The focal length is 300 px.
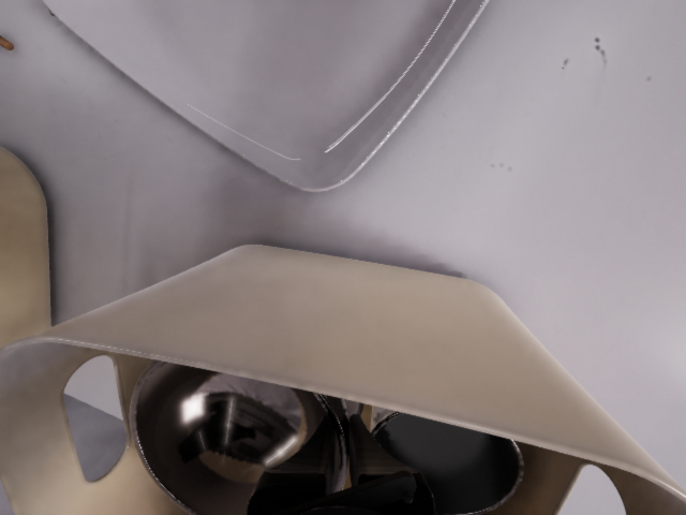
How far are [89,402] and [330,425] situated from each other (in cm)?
33.0

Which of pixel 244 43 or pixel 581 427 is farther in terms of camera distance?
pixel 244 43

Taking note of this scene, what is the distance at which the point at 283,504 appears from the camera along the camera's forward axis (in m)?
0.094

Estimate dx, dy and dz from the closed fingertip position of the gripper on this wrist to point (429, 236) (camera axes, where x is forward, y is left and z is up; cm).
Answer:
(4.2, -6.0, 11.3)

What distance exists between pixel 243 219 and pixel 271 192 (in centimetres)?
3.1

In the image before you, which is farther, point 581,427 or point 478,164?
point 478,164

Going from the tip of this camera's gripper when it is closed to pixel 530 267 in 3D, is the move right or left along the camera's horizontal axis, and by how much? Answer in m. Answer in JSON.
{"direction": "right", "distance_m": 0.127}

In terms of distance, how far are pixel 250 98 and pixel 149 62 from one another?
0.219 ft

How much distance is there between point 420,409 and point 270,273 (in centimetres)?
11.0

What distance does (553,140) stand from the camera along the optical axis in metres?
0.176

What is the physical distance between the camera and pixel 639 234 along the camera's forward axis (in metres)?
0.185

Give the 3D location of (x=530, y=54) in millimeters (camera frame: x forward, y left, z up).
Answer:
(165, -104, 113)

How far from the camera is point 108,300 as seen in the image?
0.893ft

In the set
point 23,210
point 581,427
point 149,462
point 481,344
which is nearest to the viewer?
point 581,427

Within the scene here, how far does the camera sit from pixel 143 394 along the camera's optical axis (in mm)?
160

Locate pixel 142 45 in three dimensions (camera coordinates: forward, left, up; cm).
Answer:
(18.7, 12.7, 13.4)

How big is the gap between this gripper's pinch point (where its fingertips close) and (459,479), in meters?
0.089

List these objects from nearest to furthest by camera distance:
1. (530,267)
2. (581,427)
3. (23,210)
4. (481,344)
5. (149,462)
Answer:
(581,427) < (481,344) < (149,462) < (530,267) < (23,210)

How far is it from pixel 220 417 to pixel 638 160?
0.305 meters

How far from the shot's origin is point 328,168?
0.183 meters

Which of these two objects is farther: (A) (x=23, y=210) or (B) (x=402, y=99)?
(A) (x=23, y=210)

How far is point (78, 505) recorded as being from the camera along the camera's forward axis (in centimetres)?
15.5

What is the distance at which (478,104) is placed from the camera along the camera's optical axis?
0.578 ft

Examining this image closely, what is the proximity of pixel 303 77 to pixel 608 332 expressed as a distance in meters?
0.265

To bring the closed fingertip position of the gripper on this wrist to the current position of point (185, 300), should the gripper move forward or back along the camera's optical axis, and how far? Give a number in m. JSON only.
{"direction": "back", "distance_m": 0.043}

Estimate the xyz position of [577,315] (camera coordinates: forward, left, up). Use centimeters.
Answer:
(20.7, -16.3, -4.1)

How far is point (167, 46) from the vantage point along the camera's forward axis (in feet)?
0.618
